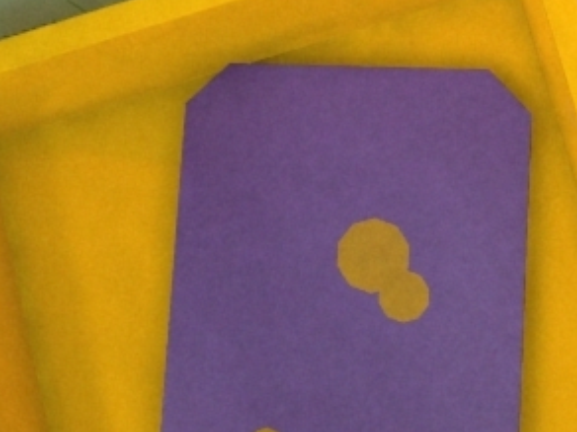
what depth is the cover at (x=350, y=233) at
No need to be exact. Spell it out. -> Fifty-two centimetres.
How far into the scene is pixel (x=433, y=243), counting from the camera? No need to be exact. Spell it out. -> Fifty-one centimetres.
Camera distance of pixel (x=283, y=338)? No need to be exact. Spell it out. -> Fifty-two centimetres.
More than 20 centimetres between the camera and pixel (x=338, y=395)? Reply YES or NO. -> YES.
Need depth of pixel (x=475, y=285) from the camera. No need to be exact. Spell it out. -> Fifty-one centimetres.
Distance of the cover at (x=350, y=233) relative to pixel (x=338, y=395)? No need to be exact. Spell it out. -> Six centimetres.
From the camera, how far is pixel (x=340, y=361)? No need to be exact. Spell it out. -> Fifty-two centimetres.
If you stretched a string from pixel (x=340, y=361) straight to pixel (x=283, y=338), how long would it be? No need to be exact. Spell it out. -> Two centimetres.
